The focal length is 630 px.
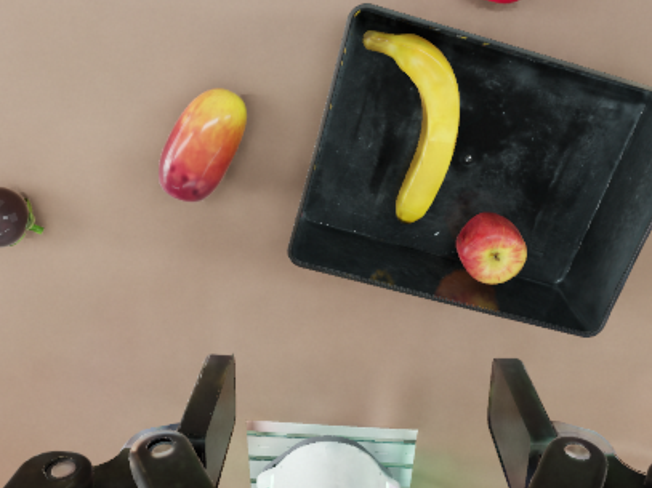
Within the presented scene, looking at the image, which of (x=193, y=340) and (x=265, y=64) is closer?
(x=265, y=64)

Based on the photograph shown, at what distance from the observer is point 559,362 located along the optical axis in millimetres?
758

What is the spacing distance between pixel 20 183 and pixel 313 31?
0.354 meters

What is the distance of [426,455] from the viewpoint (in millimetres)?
819

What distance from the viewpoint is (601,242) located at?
65.4cm

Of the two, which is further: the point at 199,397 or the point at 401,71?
the point at 401,71

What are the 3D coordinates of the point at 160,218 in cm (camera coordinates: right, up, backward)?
(-18.1, 2.8, -70.1)

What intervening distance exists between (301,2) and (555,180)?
0.318m

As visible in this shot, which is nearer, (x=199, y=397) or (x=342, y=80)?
(x=199, y=397)

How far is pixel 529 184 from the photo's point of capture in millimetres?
670

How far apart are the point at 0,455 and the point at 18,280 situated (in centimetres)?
26.8

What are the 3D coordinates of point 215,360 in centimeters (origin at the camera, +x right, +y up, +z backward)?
(-2.8, -3.0, -16.3)

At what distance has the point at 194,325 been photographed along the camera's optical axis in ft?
2.468

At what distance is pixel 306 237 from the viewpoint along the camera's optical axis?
0.656 meters

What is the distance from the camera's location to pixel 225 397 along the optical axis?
0.522 feet

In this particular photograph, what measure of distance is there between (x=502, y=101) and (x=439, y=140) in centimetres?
8.3

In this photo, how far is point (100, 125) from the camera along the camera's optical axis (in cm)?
66.3
